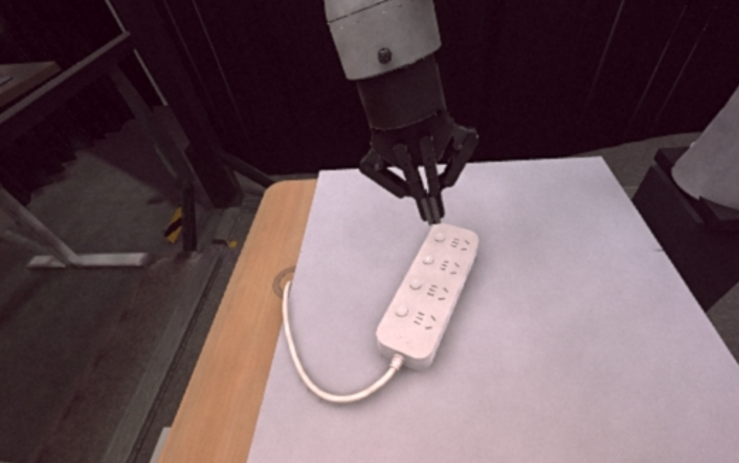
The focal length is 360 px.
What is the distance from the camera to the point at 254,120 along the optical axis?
5.502 ft

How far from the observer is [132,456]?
1005 millimetres

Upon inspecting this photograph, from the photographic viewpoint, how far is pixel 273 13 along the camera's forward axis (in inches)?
53.53

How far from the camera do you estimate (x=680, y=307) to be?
0.418m

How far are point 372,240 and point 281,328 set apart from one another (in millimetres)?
184

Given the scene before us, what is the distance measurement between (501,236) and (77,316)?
1.629 metres

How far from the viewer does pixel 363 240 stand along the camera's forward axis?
1.806 feet

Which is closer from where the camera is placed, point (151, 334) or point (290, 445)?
point (290, 445)

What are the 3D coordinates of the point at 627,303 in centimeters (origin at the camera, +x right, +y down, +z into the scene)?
(31.3, 8.7, 43.0)

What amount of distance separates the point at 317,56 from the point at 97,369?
1.415 meters

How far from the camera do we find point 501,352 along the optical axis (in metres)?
0.404

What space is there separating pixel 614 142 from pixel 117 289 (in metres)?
2.330

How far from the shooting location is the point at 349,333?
444mm

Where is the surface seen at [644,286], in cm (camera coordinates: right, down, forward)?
(34.4, 6.9, 44.3)

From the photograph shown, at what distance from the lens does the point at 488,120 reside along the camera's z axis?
1.593 meters

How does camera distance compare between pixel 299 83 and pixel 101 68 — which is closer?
pixel 101 68

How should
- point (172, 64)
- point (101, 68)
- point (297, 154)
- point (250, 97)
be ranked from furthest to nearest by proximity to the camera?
point (297, 154) → point (250, 97) → point (172, 64) → point (101, 68)
